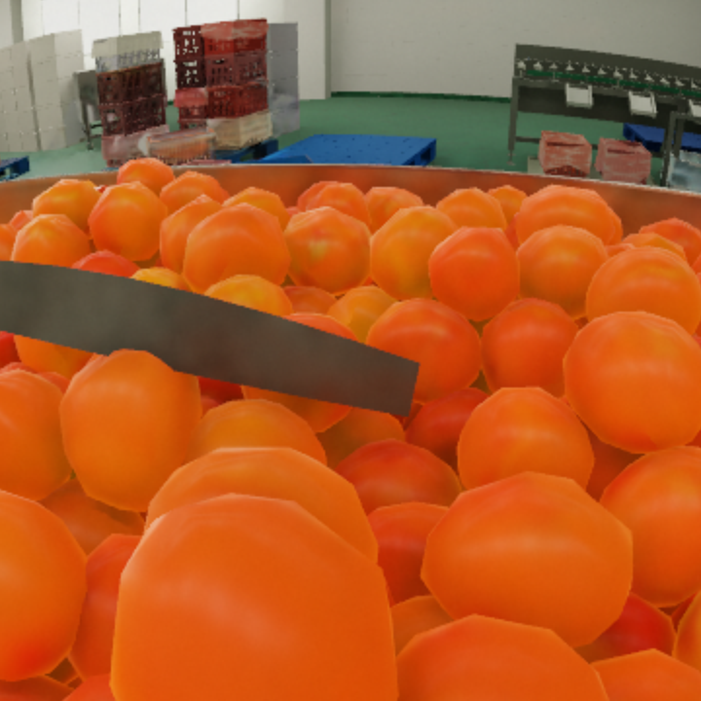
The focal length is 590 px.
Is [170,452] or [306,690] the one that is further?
[170,452]

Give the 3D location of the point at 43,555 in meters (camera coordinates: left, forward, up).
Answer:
(0.043, 0.070, -0.027)

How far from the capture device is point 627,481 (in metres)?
0.094

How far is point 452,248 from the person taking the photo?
14.2 cm

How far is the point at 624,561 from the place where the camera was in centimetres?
7.0

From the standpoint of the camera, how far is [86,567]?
7.8 centimetres

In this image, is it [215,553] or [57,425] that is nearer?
[215,553]

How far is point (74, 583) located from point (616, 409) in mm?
93

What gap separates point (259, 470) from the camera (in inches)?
2.73

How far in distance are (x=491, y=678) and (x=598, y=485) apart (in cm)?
7.1

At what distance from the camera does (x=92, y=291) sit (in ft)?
0.342

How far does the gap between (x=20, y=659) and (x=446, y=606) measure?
2.37 inches

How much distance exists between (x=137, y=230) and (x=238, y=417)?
119 millimetres

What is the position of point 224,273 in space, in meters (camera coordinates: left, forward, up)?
(0.036, 0.165, 0.022)

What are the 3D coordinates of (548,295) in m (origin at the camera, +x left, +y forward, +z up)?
(-0.051, 0.147, 0.015)

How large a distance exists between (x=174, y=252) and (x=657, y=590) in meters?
0.163

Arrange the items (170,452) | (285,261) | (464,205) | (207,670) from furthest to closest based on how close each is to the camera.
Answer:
1. (464,205)
2. (285,261)
3. (170,452)
4. (207,670)

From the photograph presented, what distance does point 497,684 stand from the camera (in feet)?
0.144

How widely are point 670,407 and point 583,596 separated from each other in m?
0.043

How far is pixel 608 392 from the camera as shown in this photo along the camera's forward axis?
0.325 feet

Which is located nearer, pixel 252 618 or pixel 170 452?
pixel 252 618

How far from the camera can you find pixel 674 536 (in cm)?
8.4

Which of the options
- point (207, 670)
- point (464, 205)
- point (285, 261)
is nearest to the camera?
point (207, 670)
